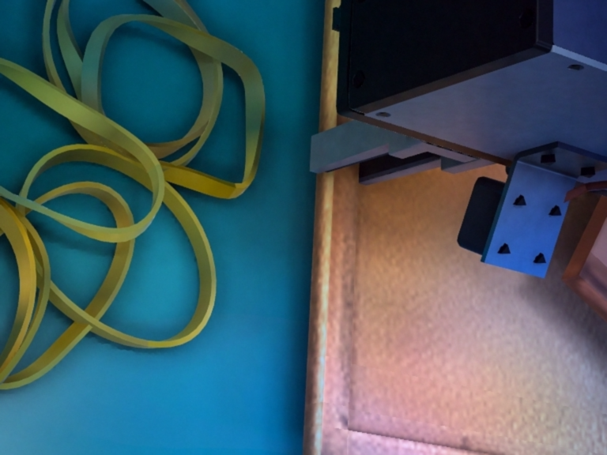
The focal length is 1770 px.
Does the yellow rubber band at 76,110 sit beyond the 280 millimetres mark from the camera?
yep

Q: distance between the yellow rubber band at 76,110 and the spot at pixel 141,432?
That's roughly 112 millimetres.

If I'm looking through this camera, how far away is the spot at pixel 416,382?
Depth: 649 millimetres.

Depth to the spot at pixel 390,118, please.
Approximately 526 millimetres.

